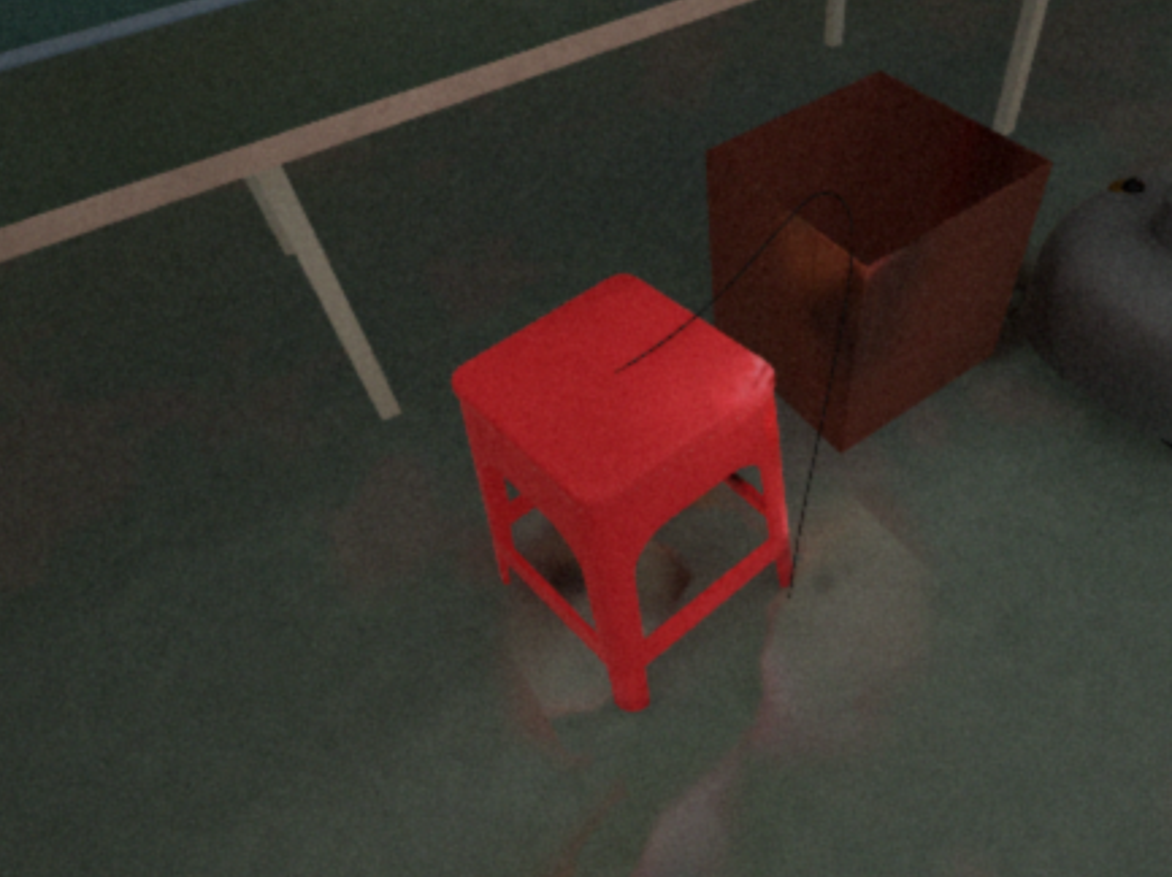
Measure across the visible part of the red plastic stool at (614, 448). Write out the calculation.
Actual size ≈ 47.7 cm
Opposite edges: (515, 333), (736, 590)
Size in the image = √((736 − 515)² + (590 − 333)²) = 339 px
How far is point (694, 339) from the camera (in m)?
1.020
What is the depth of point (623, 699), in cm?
118.9
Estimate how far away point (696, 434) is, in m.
0.925
